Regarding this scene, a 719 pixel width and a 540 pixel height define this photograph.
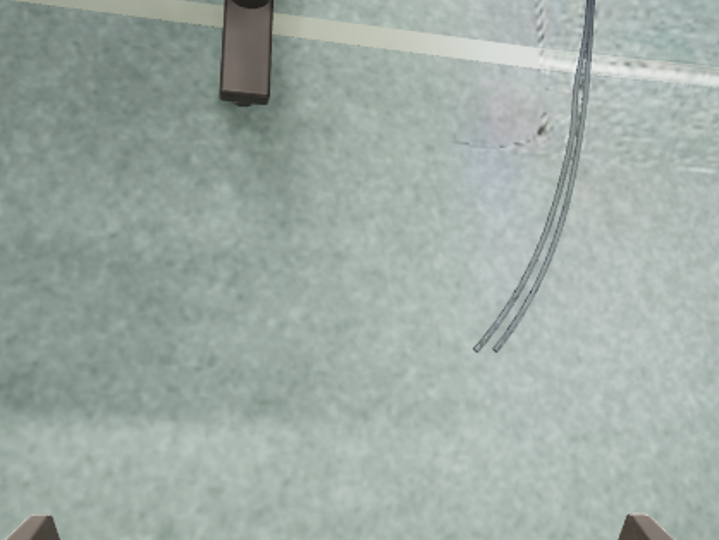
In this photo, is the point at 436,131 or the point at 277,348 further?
the point at 436,131

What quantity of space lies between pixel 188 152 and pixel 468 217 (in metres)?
0.355

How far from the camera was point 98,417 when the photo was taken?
75.8 cm

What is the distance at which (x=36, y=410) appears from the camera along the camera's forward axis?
29.38 inches

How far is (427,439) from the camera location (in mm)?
831

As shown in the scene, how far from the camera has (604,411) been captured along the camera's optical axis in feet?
2.910

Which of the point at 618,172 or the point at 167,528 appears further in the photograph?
the point at 618,172

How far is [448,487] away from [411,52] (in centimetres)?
55.0

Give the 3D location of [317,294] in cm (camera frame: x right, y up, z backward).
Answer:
(-5.0, -2.9, -84.2)

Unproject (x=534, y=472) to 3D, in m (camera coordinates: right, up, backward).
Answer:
(0.205, -0.237, -0.849)

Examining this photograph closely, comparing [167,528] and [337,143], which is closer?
[167,528]

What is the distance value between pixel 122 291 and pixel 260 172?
214 mm

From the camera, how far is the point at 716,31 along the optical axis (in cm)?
106.5

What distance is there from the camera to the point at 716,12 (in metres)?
1.074

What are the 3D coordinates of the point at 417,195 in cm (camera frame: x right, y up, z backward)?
(7.2, 9.4, -90.0)

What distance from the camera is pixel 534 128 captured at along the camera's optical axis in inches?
37.79

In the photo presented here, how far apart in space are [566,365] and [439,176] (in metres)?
0.283

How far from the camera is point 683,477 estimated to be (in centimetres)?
88.9

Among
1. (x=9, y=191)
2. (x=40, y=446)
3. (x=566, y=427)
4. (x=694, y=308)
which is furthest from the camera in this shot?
(x=694, y=308)

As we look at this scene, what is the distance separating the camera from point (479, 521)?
2.695 ft

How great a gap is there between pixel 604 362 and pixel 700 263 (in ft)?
0.664

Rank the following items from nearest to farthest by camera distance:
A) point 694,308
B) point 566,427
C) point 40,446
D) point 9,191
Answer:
point 40,446 < point 9,191 < point 566,427 < point 694,308
